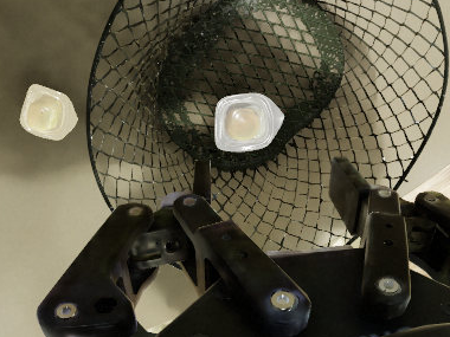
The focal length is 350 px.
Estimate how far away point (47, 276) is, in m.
0.326
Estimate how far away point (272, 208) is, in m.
0.295
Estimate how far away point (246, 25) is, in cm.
24.3
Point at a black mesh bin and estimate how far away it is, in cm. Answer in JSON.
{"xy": [244, 1], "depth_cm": 23.3}
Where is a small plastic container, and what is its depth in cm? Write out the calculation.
Location: (257, 129)
Edges: (215, 122), (283, 122)
Span in the image = 283 − 215 = 68 px
Actual span ≈ 4.8 cm
Depth = focal length × actual span / span in the image = 350 × 4.8 / 68 = 24.7 cm
